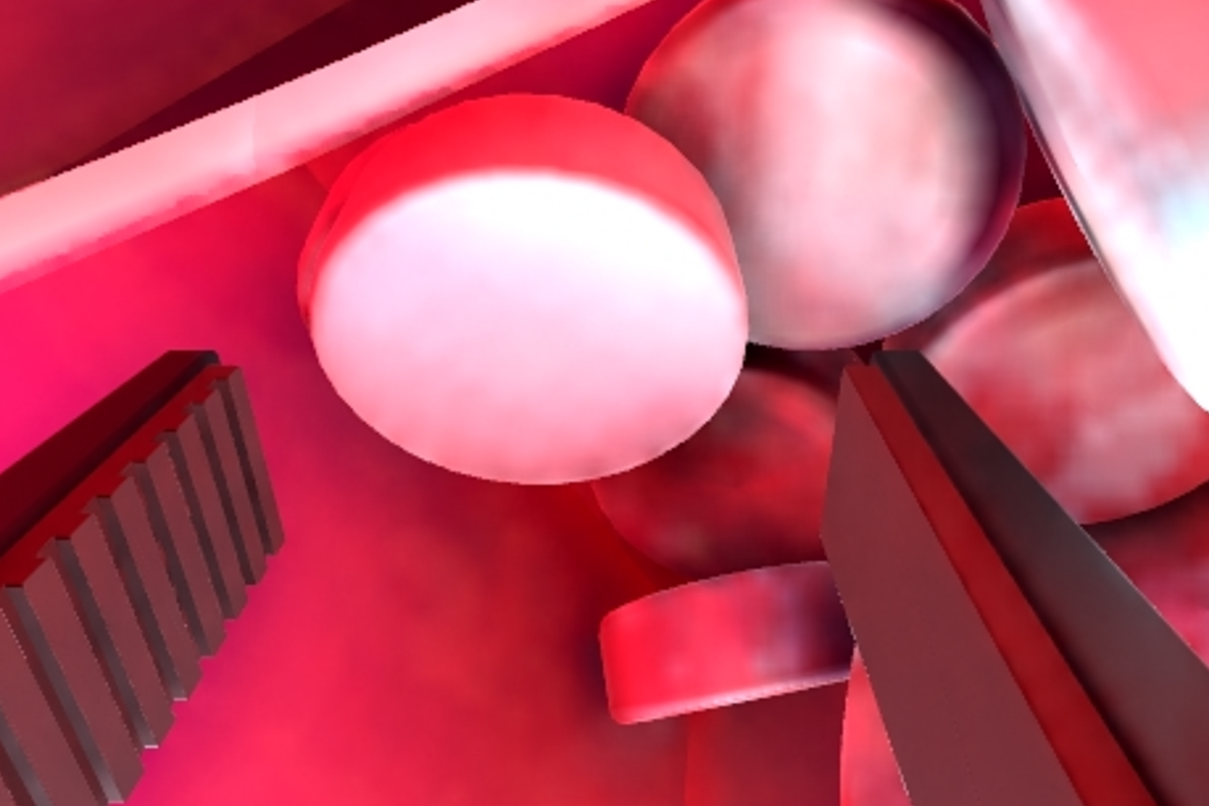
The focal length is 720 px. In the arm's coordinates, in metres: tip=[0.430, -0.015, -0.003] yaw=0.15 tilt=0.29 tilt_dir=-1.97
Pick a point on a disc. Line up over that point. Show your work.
Disc: at (712, 646)
Spot straight below the gripper: (572, 373)
Error right in the image ≈ 0.020 m
Error up in the image ≈ -0.049 m
Image right, in the arm's axes = (cos(yaw), sin(yaw)) = (cos(0.15), sin(0.15)) = (0.989, 0.149)
Image up, in the arm's axes = (-sin(yaw), cos(yaw)) = (-0.149, 0.989)
Move = error right × image right + error up × image up = 0.020 × (0.989, 0.149) + (-0.049) × (-0.149, 0.989) = (0.027, -0.045) m
Target = tip + move = (0.430, -0.015) + (0.027, -0.045) = (0.457, -0.060) m
Length of the move = √(0.027² + (-0.045)²) = 0.052 m
Lined up already (within 0.02 m)? 0.052 ≥ 0.02, so no
